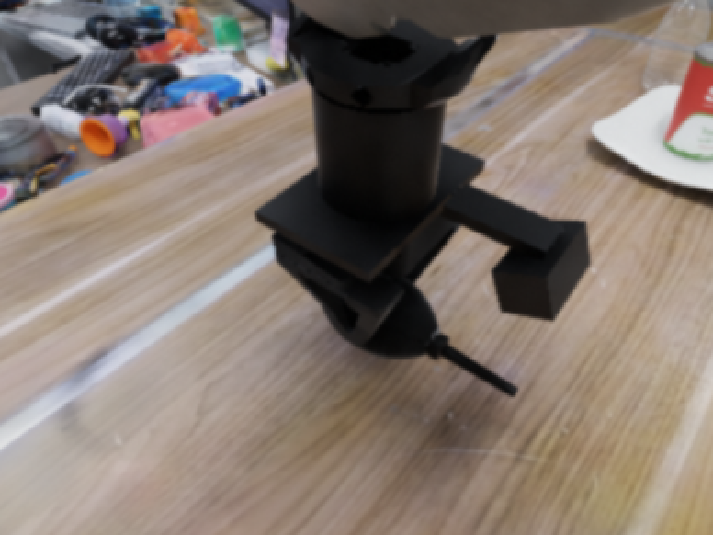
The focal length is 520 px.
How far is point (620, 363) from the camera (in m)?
0.373
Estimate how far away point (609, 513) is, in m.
0.296
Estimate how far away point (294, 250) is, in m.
0.249
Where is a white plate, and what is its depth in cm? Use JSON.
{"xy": [640, 133], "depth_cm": 60.9}
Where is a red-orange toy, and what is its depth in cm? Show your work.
Pixel: (175, 50)
Edges: (137, 55), (196, 37)
Size in the image = √((196 − 137)² + (55 − 37)²) = 62 px
Actual size ≈ 14.2 cm
Depth = focal length × actual size / size in the image = 520 × 14.2 / 62 = 119.1 cm
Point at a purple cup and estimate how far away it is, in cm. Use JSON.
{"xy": [94, 133], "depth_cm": 90.0}
